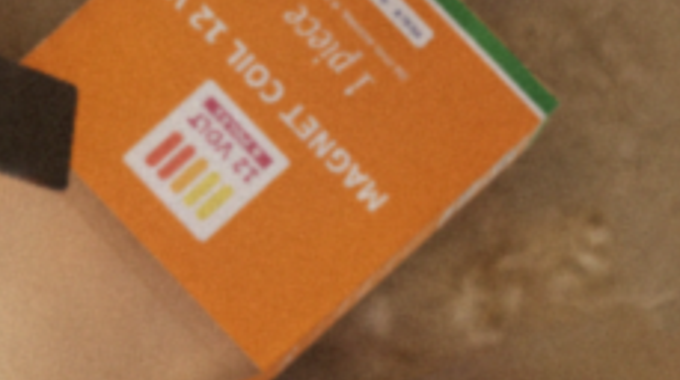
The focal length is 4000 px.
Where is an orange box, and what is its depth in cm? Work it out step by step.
Position in the image: (289, 185)
Edge pixels: (45, 38), (317, 338)
Span in the image = √((317 − 45)² + (338 − 38)²) = 405 px
Physical span ≈ 10.7 cm
Distance = focal length × physical span ÷ span in the image = 4000 × 10.7 ÷ 405 = 105.7 cm
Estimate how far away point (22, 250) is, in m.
1.095
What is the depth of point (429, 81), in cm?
105.0
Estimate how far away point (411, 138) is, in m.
1.048
